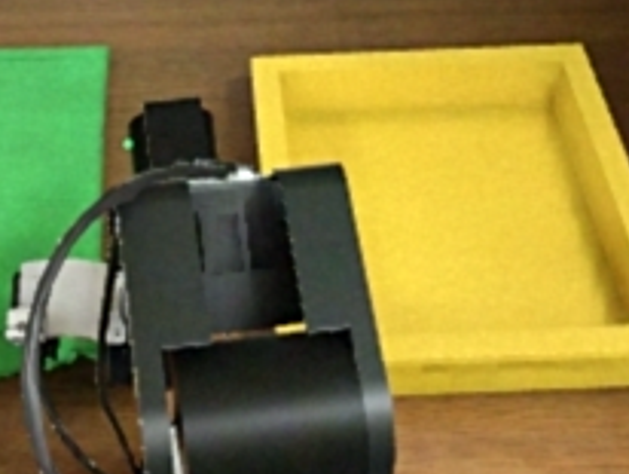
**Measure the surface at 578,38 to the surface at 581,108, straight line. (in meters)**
About 0.191 m

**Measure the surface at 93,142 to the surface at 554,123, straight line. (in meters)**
About 0.412 m

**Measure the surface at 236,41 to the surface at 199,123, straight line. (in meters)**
About 0.507 m

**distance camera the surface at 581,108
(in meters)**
About 1.142 m

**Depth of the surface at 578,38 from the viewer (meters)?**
About 1.311 m

